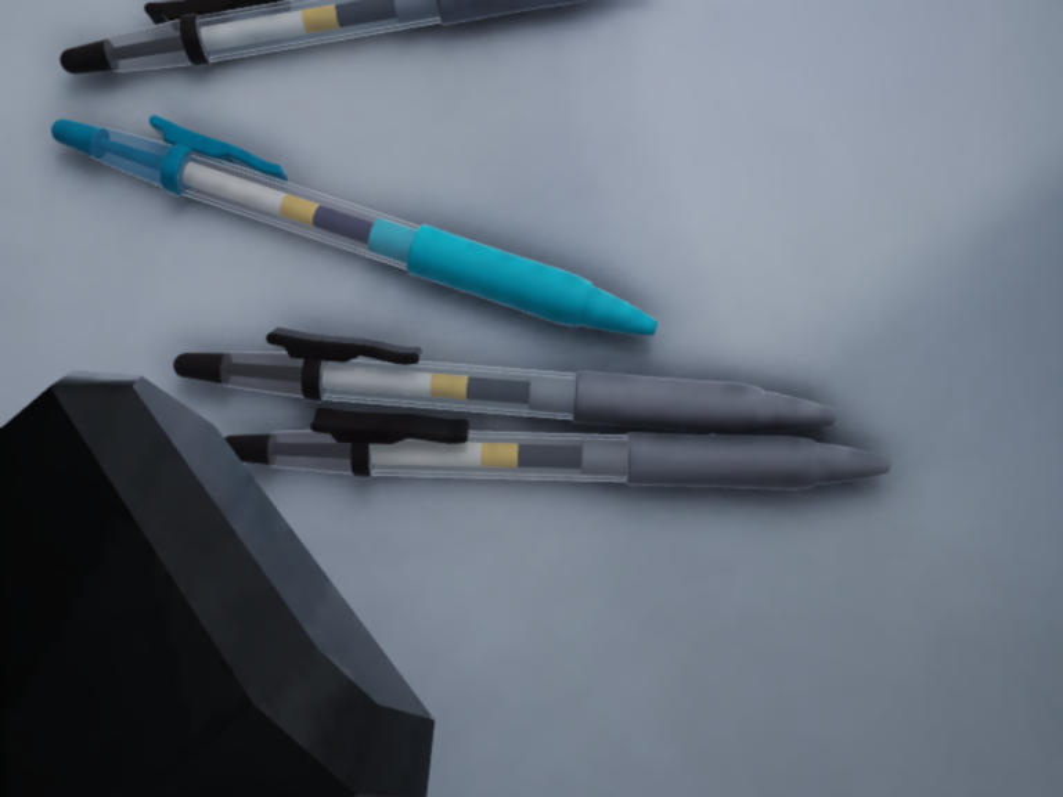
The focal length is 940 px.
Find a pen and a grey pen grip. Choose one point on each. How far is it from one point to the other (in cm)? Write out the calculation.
Pen: pixel (217, 170), depth ≈ 21.2 cm
Grey pen grip: pixel (727, 454), depth ≈ 20.1 cm
Offset in the image plane ≈ 13.0 cm
Depth offset = 21.2 − 20.1 = 1.1 cm
Distance = √(offset in the image plane² + depth offset²) = √(13.0² + 1.1²) = 13.0 cm
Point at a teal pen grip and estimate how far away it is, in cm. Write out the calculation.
Location: (428, 255)
Edge pixels: (409, 246), (655, 328)
Size in the image = √((655 − 409)² + (328 − 246)²) = 259 px
Actual size ≈ 5.8 cm
Depth = focal length × actual size / size in the image = 940 × 5.8 / 259 = 21.1 cm
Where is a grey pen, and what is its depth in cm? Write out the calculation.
Location: (457, 457)
Edge pixels: (231, 434), (628, 462)
Size in the image = √((628 − 231)² + (462 − 434)²) = 398 px
Actual size ≈ 8.7 cm
Depth = focal length × actual size / size in the image = 940 × 8.7 / 398 = 20.5 cm
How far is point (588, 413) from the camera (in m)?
0.204
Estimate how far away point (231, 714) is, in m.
0.080
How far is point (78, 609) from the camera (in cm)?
8.7
